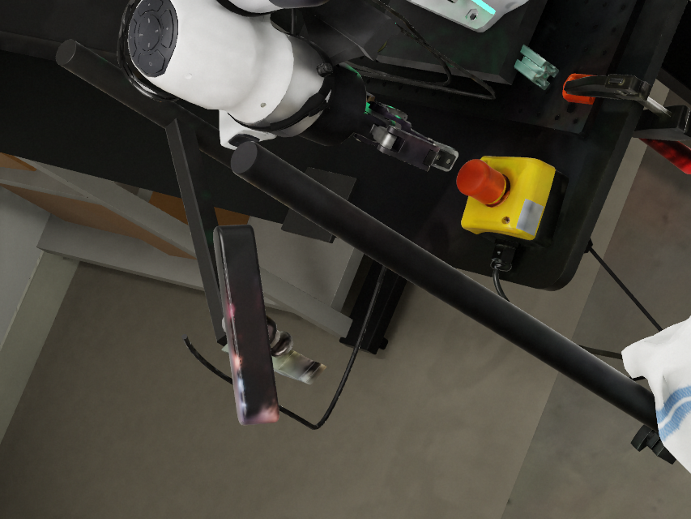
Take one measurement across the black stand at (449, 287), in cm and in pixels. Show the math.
Physical size ≈ 2.7 cm
Endpoints: (441, 300), (459, 271)
Apparent size = √((459 − 441)² + (300 − 271)²) = 34 px
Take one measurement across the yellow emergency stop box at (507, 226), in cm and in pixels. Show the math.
Physical size ≈ 11.5 cm
Endpoints: (495, 269), (527, 157)
Apparent size = √((527 − 495)² + (269 − 157)²) = 116 px
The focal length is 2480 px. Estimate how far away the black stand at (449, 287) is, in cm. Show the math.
Distance from the camera = focal length × physical size ÷ apparent size = 2480 × 2.7 ÷ 34 = 196.9 cm
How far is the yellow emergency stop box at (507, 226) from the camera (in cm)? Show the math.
Distance from the camera = focal length × physical size ÷ apparent size = 2480 × 11.5 ÷ 116 = 245.9 cm
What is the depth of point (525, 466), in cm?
347.5
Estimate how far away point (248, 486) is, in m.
3.80
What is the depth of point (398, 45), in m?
2.62
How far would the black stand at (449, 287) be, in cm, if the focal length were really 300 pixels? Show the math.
Distance from the camera = focal length × physical size ÷ apparent size = 300 × 2.7 ÷ 34 = 23.8 cm
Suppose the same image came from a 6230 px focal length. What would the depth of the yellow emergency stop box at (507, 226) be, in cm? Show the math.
Distance from the camera = focal length × physical size ÷ apparent size = 6230 × 11.5 ÷ 116 = 617.6 cm
